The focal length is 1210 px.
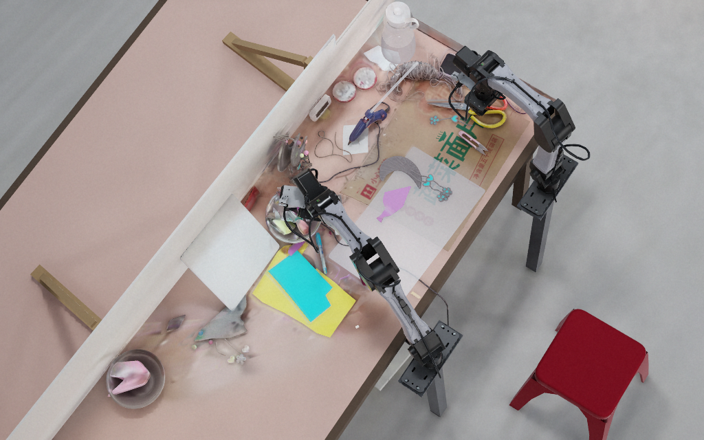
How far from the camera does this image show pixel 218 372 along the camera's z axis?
11.282ft

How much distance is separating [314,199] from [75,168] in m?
0.859

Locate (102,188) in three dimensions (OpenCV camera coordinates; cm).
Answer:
(-75.4, -9.7, 365.8)

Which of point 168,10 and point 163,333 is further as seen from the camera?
point 168,10

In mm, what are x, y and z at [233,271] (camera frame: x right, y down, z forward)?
(-338, 148, 3445)

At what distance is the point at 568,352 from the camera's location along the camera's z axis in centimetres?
373.1

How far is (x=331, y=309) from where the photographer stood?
3.464 meters

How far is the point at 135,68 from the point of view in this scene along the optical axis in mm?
3780

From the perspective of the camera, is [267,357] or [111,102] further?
[111,102]

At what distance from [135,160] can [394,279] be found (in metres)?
0.986

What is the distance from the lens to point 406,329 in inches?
127.22

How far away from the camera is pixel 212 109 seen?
3709 millimetres

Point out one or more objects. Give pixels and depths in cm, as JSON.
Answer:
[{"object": "translucent plastic sheet", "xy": [416, 229], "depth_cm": 351.6}, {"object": "brown cardboard mat", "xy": [397, 139], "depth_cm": 361.4}, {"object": "yellow sheet", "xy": [273, 295], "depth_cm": 349.5}, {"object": "stool", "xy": [581, 370], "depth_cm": 370.9}, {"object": "white board", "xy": [242, 249], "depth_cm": 344.9}]

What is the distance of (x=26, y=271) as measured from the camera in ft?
11.788

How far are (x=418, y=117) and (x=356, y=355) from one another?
74.7 cm

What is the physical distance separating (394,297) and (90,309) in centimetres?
93.5

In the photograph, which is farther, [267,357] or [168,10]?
[168,10]

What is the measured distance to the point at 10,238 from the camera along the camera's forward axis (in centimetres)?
363.2
